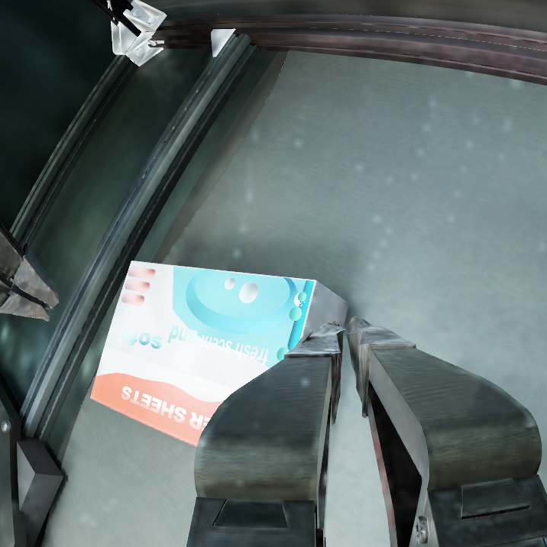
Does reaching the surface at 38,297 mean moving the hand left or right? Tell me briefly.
Should be left.
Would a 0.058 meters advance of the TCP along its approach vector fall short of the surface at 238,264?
Yes.
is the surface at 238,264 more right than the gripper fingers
No.
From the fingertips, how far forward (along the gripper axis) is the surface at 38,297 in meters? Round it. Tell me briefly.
Still 0.07 meters.
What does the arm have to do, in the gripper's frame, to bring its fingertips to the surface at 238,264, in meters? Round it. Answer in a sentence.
Move the gripper 0.05 meters to the left, 0.04 meters down and 0.11 meters forward.
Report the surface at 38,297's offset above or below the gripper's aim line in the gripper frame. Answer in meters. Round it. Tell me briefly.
It's 0.04 meters down in the gripper's frame.
